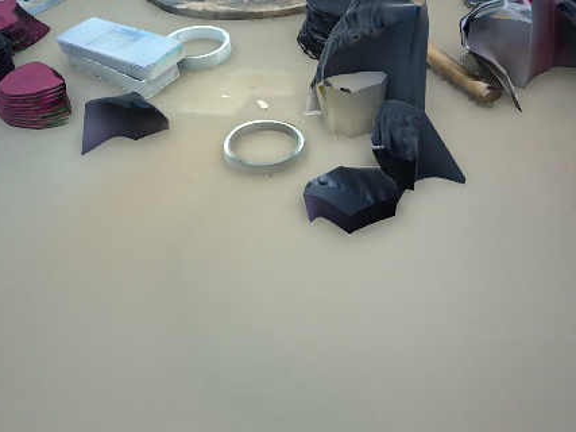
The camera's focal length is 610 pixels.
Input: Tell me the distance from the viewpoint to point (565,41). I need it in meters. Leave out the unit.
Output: 0.741
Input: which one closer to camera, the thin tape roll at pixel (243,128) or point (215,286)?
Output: point (215,286)
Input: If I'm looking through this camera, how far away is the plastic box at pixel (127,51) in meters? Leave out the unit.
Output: 0.757
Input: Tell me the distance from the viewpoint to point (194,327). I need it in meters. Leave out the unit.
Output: 0.513
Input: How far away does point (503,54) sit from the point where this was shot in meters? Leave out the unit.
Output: 0.718
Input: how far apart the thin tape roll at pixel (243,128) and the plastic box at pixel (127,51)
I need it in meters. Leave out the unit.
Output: 0.194
